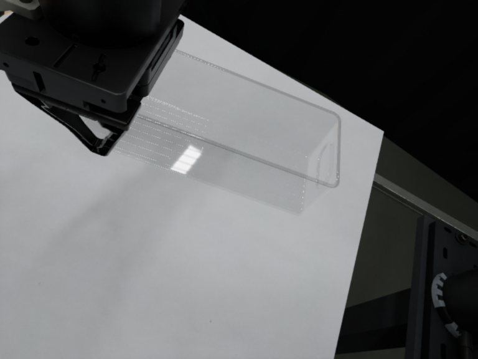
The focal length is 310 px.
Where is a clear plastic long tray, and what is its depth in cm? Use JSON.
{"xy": [249, 151], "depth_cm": 36.8}
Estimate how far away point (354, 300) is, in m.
1.056
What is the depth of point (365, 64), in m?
1.425
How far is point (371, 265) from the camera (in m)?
1.150
